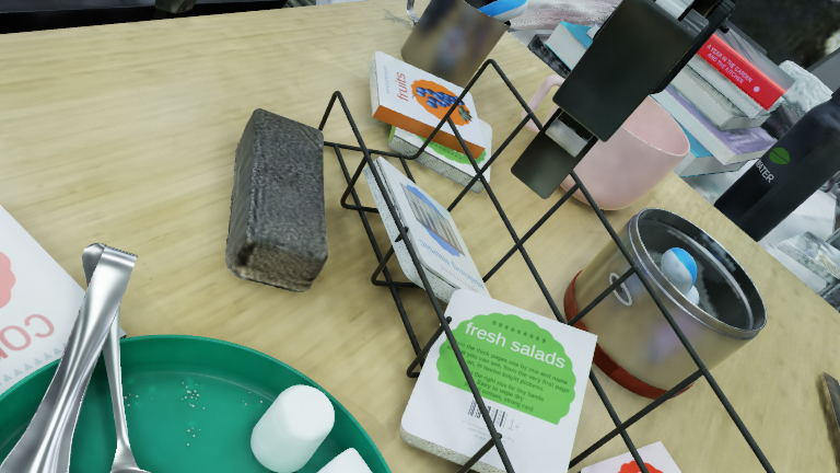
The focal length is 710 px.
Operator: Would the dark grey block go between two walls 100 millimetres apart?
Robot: yes
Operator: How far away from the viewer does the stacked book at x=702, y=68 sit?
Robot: Looks like 988 millimetres.
